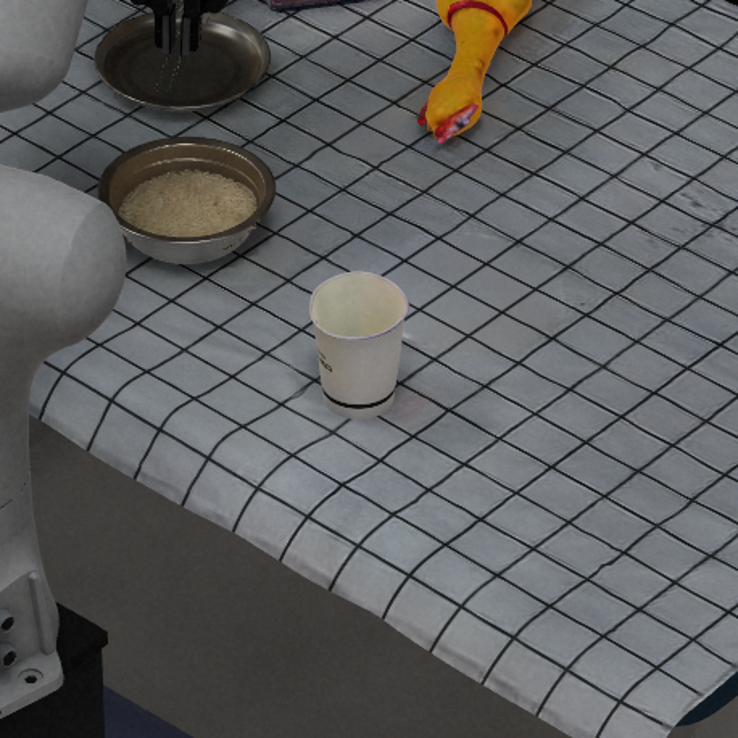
Question: Depth to the white cup at 366,356, please.
Answer: Approximately 3.53m.

Question: Quick one: depth of the metal bowl at 194,150?
Answer: Approximately 3.77m.

Question: Guess how far point 335,564 is from the lens.
Answer: Approximately 3.47m.

Question: Estimate the camera's range to point 316,550.
Answer: Approximately 3.48m.

Question: What's the range from the camera to point 66,353?
Answer: Approximately 3.63m.

Question: Give the depth of point 89,390 relative to the camera.
Answer: Approximately 3.61m.

Question: depth of point 434,590
Answer: Approximately 3.44m.

